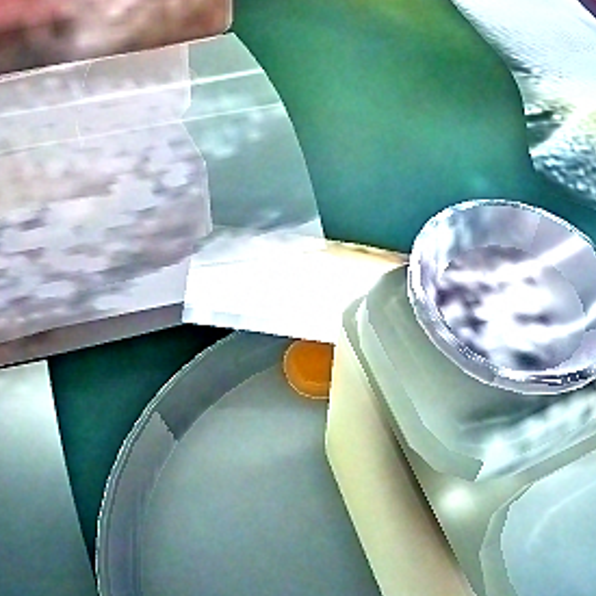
The actual distance between the spot at pixel (278, 430) and the spot at pixel (547, 434) is close to 10.8 cm.
Along the camera's viewing axis, the spot at pixel (193, 425) is 18.8 cm out.
In camera coordinates, the spot at pixel (278, 430) has a depth of 18.8 cm.
The range from the camera to the spot at pixel (594, 341) is 9.2 cm.
